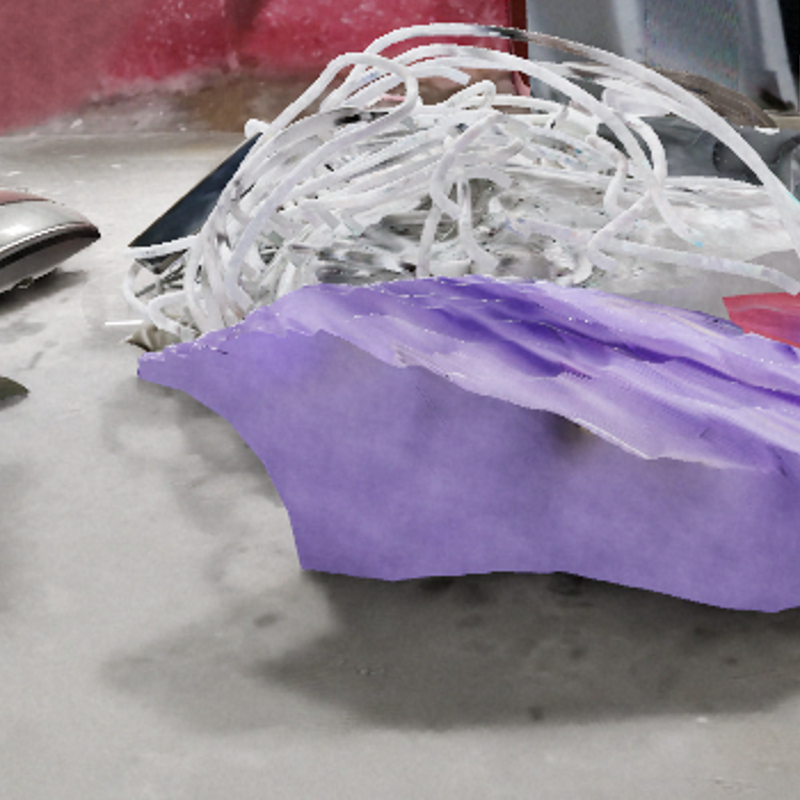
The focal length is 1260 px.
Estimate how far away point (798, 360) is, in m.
0.832
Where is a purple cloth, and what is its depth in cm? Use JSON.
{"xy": [702, 488], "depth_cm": 70.2}
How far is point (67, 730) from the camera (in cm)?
66.5
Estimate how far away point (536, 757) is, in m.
0.616
